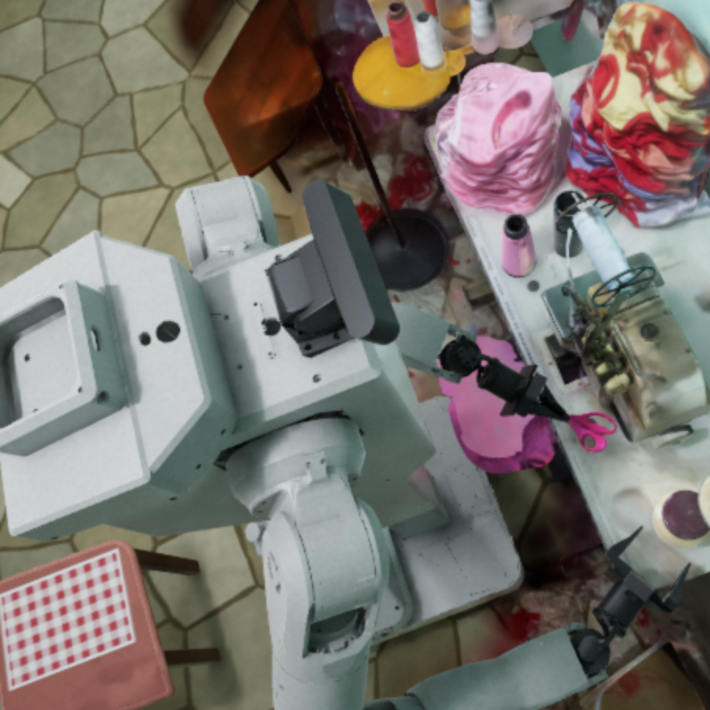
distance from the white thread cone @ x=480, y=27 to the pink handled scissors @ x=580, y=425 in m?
0.83

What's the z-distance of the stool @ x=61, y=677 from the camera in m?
1.87

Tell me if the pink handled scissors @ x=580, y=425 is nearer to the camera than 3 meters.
Yes.

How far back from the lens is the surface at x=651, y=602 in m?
1.31

